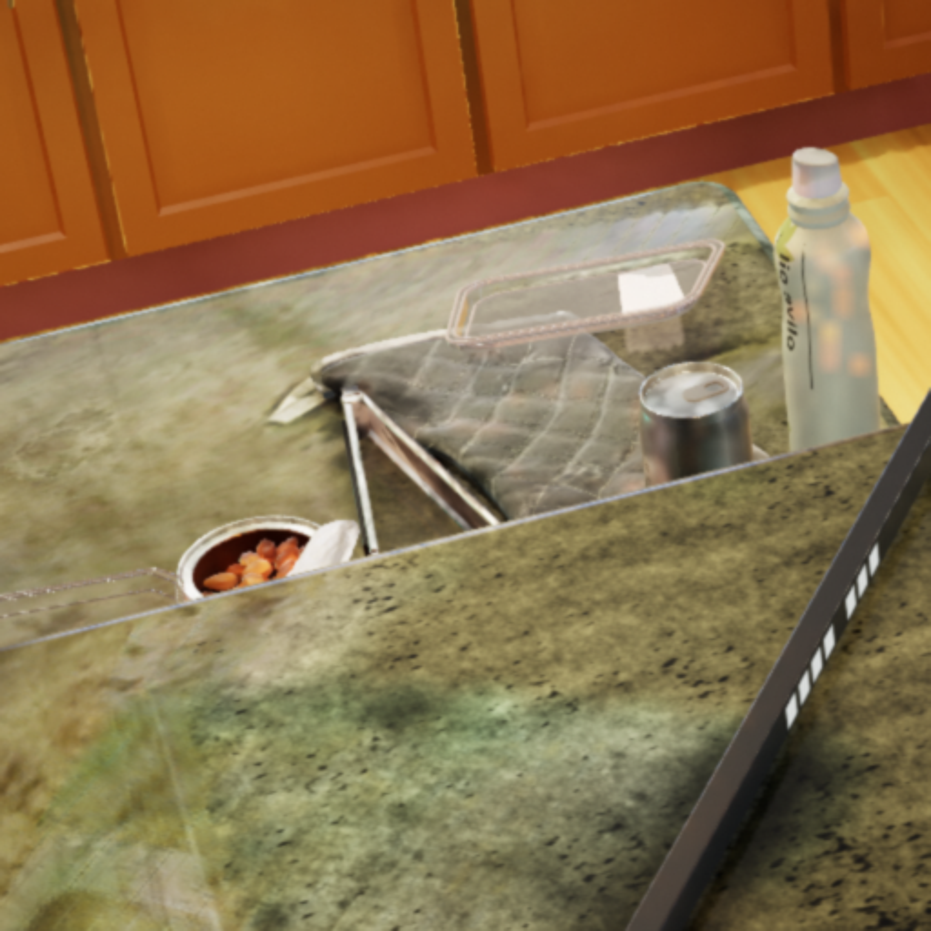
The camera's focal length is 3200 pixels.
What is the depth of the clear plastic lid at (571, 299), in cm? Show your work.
True size ≈ 16.2 cm
Opposite edges: (449, 321), (712, 275)
Apparent size = √((712 - 449)² + (321 - 275)²) = 267 px
Distance = focal length × true size / apparent size = 3200 × 16.2 / 267 = 194.2 cm
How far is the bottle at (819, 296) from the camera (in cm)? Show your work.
True size ≈ 4.6 cm
Opposite edges: (782, 300), (868, 293)
Apparent size = √((868 - 782)² + (300 - 293)²) = 86 px
Distance = focal length × true size / apparent size = 3200 × 4.6 / 86 = 171.2 cm
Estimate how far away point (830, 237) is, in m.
1.69
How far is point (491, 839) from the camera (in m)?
1.31
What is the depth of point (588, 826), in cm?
130.8
